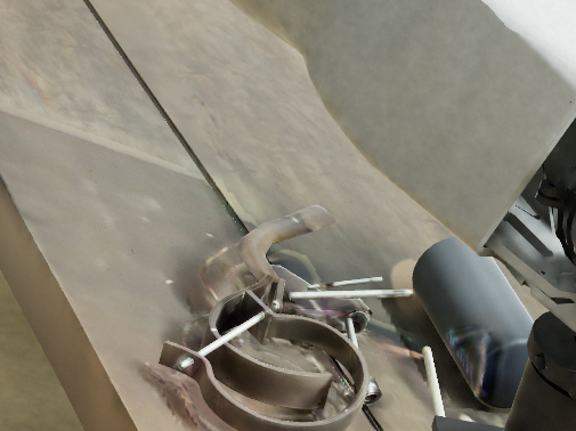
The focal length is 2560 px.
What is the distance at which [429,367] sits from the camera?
1.34 metres

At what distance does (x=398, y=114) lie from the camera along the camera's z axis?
3.443 feet

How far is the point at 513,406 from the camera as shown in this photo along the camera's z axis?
3.510 ft

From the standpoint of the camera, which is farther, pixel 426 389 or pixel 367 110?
pixel 426 389

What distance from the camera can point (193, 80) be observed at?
179.4 cm

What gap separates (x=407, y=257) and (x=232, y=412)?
299mm

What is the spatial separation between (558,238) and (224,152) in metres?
0.64

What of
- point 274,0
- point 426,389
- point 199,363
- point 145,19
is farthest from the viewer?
point 145,19

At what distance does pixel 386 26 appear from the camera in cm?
105.3

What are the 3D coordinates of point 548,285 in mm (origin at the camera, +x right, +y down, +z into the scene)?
(106, 29, 1039)

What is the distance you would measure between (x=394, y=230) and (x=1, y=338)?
4.685 feet

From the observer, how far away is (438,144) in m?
1.04

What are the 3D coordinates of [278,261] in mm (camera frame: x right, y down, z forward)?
(-6, 29, 1586)

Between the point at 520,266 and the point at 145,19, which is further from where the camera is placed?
the point at 145,19

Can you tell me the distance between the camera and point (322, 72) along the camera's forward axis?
1075 mm

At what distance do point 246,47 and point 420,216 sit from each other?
244 mm

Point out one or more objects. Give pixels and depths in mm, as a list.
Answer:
- curved brown metal bands [269,284]: 1469 mm
- long thin rod [429,360]: 1347 mm
- thin metal rod [300,297]: 1450 mm

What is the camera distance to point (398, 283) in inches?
63.10
